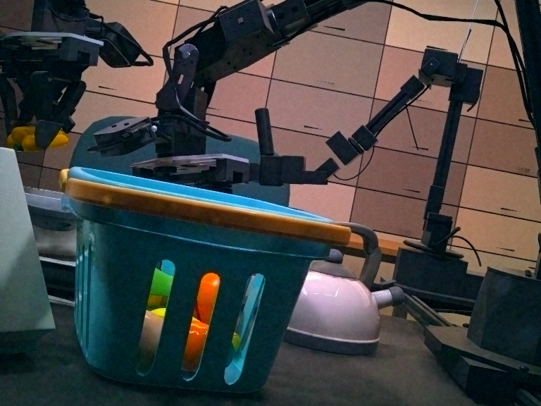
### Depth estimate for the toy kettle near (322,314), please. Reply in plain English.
The camera is separated from the toy kettle near (322,314) by 71 cm.

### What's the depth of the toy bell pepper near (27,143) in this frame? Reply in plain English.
The distance between the lens and the toy bell pepper near (27,143) is 78 cm.

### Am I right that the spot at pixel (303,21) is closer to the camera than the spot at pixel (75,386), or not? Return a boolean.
false

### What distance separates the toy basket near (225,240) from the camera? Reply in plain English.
By my estimate, the toy basket near (225,240) is 47 cm from the camera.

